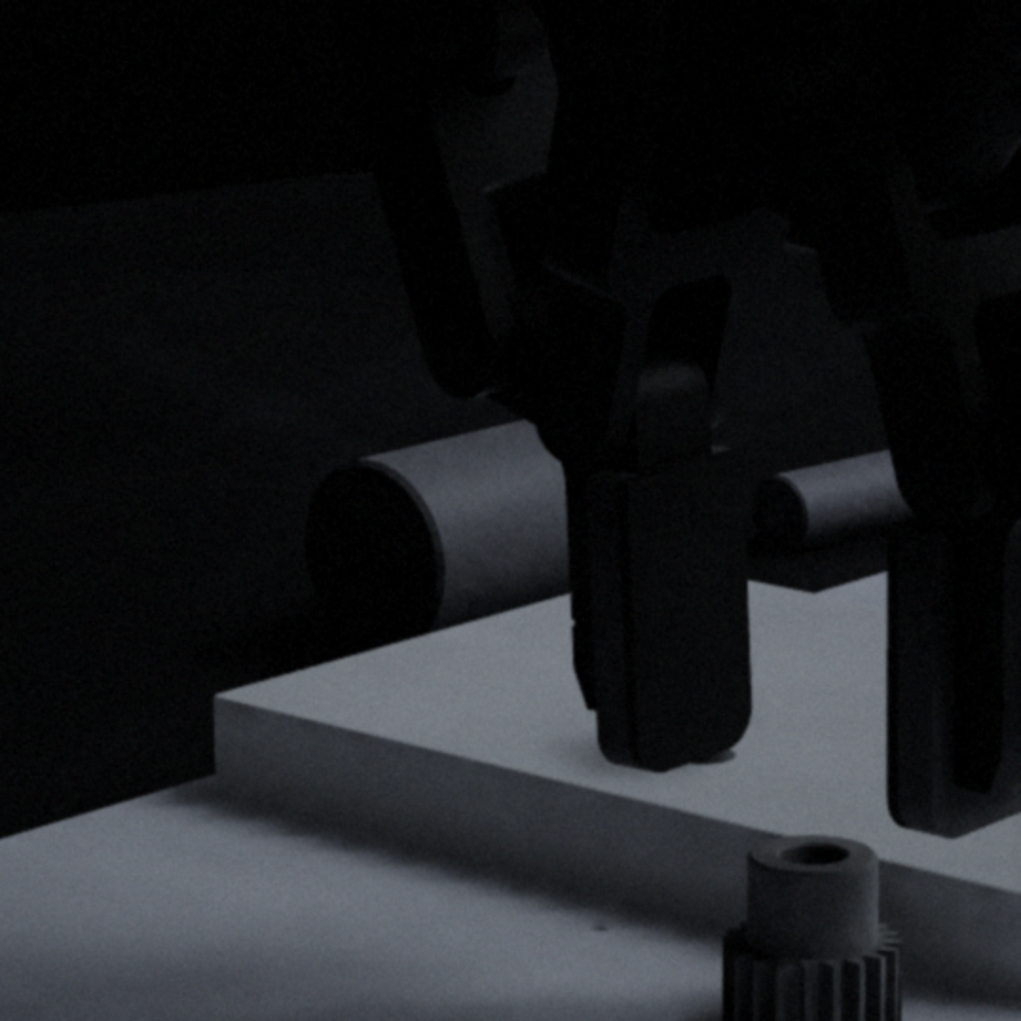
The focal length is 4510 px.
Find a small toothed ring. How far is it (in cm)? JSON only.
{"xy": [813, 904], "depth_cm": 54.5}
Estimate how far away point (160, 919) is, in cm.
60.1
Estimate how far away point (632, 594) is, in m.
0.55
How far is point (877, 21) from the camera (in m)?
0.50
